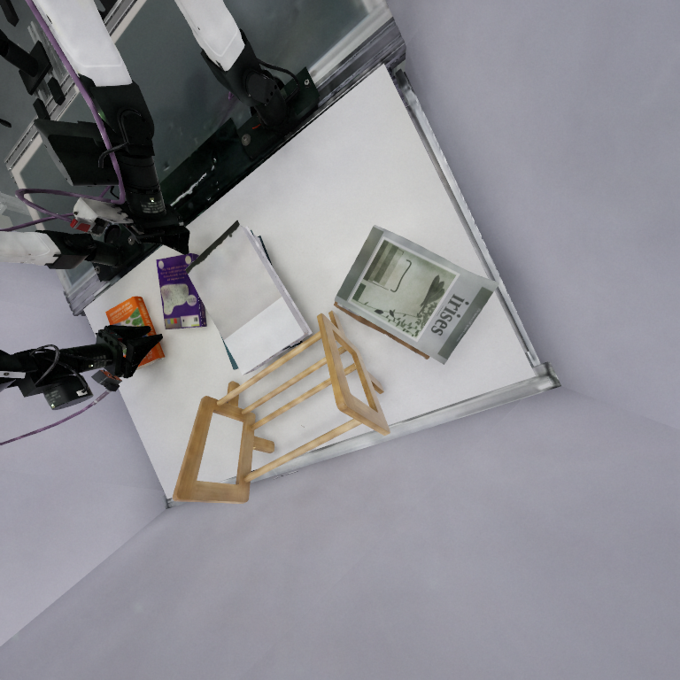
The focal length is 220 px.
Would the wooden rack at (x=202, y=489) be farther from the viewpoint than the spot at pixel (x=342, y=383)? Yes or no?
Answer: Yes
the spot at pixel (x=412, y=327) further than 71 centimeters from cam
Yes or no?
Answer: No
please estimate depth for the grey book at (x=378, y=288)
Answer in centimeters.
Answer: 37.2 centimeters
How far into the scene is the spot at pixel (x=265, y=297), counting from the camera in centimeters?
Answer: 43.1 centimeters
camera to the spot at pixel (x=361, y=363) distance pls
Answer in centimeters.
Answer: 45.0 centimeters
